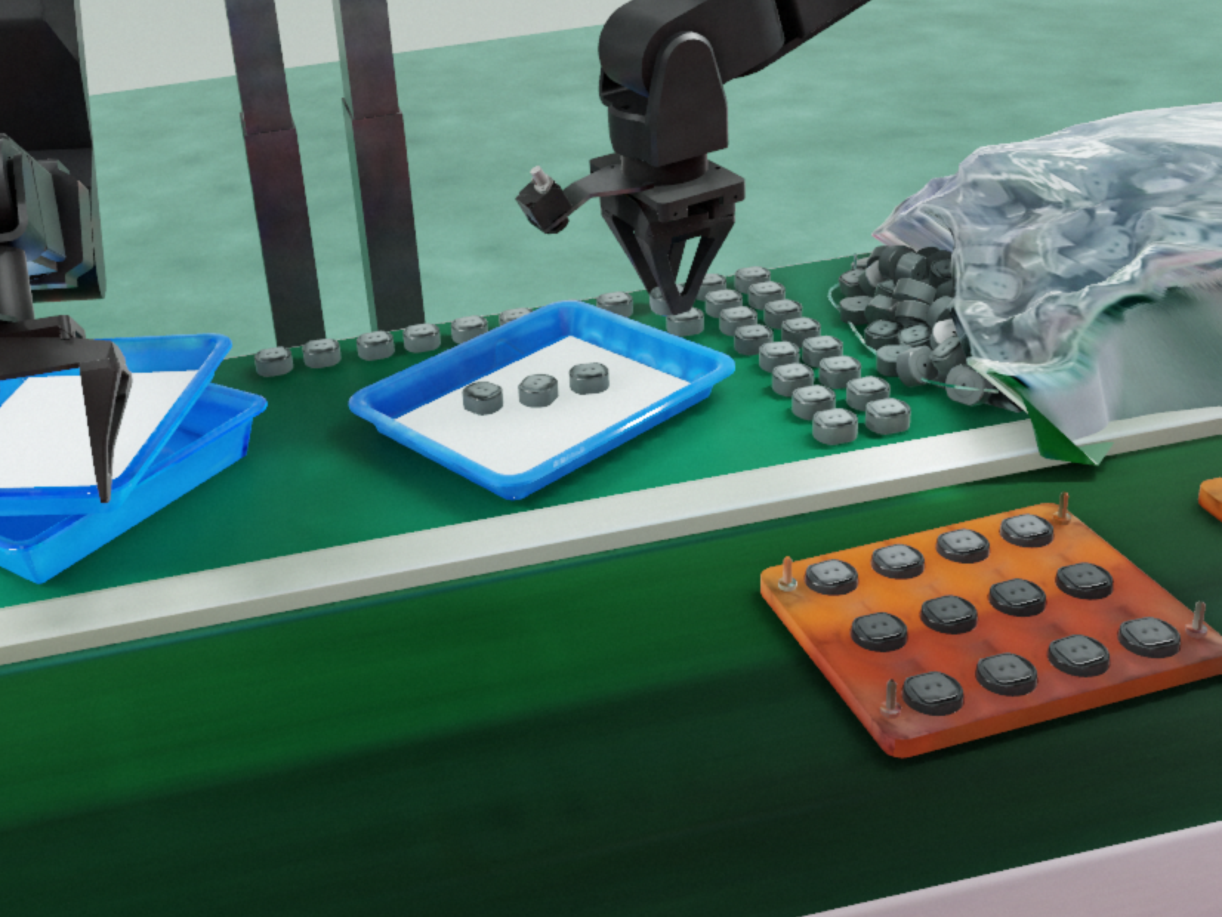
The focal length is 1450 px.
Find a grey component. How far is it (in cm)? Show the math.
Position in the image: (1023, 596)
Edges: (988, 597), (1045, 597)
Apparent size = 1045 - 988 = 57 px
Real size: about 2.9 cm
Distance = focal length * real size / apparent size = 1450 * 2.9 / 57 = 73.8 cm
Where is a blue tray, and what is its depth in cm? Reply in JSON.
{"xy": [534, 335], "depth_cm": 108.5}
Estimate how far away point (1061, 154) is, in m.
1.006
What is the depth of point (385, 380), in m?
1.011
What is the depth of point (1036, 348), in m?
0.919
